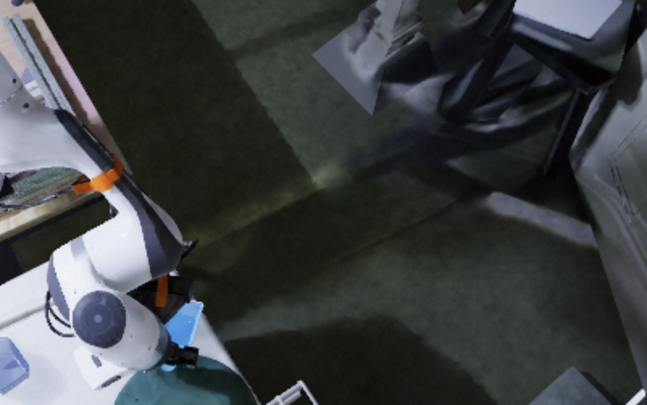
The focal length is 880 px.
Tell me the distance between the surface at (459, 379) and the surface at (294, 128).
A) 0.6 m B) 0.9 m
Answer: B)
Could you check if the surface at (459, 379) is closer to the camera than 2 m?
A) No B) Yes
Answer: A)
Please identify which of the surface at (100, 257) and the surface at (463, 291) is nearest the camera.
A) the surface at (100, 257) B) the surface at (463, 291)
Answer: A)
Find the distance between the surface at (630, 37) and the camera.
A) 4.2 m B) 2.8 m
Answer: B)
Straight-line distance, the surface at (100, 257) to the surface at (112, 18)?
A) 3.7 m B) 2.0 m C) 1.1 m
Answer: B)
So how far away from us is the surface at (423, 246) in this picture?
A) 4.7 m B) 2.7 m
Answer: B)
